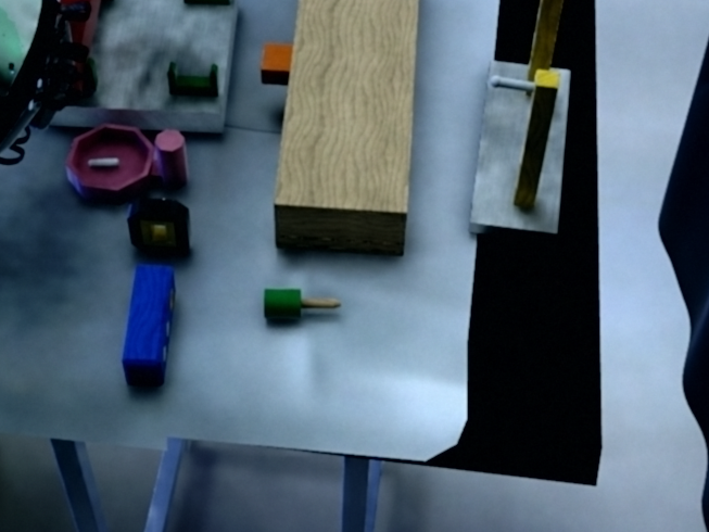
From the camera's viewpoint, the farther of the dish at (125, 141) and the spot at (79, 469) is the spot at (79, 469).
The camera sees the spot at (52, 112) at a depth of 35.3 inches.
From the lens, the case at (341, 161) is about 35.8 inches away.
